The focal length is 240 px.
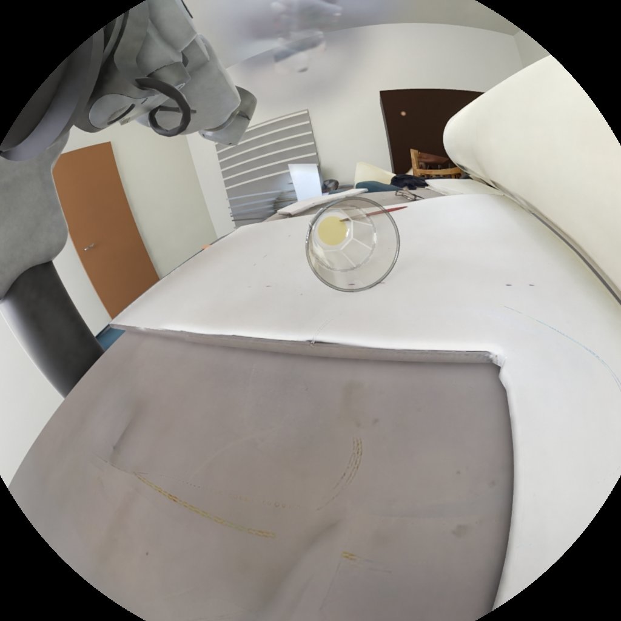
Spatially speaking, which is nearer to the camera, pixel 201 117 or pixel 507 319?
pixel 507 319

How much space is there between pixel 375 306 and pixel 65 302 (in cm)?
44.1

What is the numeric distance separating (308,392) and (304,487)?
0.065m

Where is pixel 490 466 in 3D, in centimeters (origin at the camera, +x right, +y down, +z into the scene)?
(9.3, 8.0, 8.1)

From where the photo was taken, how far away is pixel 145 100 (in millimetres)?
72

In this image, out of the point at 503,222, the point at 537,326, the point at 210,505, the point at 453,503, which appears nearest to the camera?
the point at 453,503

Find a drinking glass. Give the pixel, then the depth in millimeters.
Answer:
(351, 236), 302 millimeters

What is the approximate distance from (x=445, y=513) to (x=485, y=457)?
37 millimetres

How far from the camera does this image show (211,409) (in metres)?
0.156

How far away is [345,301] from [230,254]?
0.968 ft

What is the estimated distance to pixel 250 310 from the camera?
23.8cm

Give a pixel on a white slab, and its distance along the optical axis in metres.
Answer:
(306, 204), 0.673 metres

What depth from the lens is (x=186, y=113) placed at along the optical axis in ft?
0.279

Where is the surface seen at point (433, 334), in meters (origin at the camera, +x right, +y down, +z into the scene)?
(0.088, 0.017, 0.157)

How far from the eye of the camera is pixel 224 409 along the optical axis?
154 millimetres

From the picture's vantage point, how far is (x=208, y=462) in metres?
0.120

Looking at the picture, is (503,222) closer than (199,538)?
No

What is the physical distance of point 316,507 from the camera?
91 mm

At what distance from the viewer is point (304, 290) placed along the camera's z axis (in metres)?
0.249
